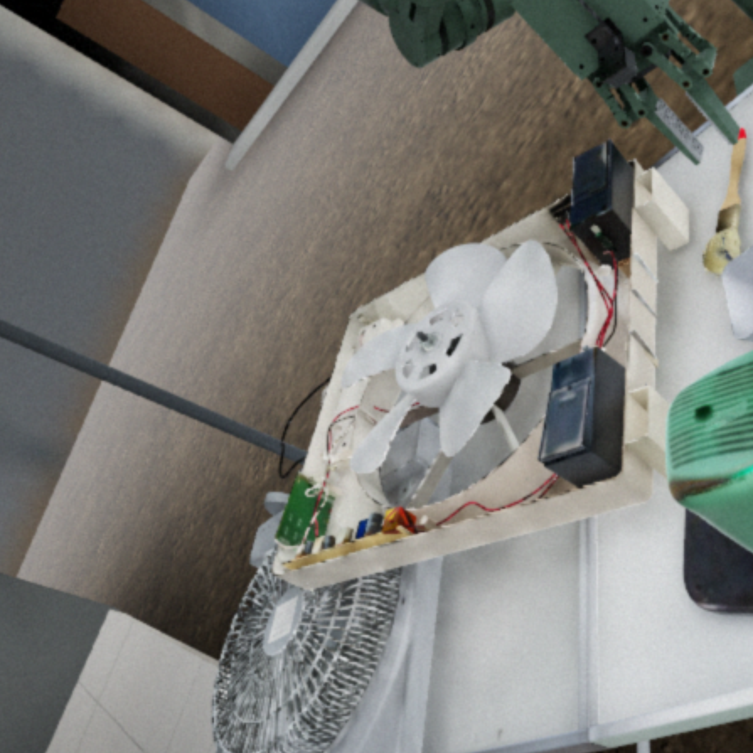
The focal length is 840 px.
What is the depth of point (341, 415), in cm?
102.1
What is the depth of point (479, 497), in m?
0.760
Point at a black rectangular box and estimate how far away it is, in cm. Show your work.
Location: (598, 182)
Opposite edges: (598, 275), (604, 141)
Apparent size = √((604 - 598)² + (275 - 141)²) = 134 px
Physical size ≈ 13.7 cm
Depth = focal length · physical size / apparent size = 840 · 13.7 / 134 = 85.9 cm
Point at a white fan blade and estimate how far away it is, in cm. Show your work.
Location: (474, 376)
Opposite edges: (355, 471), (528, 240)
Apparent size = √((528 - 355)² + (471 - 240)²) = 289 px
Physical size ≈ 28.1 cm
Depth = focal length · physical size / apparent size = 840 · 28.1 / 289 = 81.7 cm
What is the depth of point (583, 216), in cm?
80.3
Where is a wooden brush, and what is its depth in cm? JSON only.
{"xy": [726, 221], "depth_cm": 78.7}
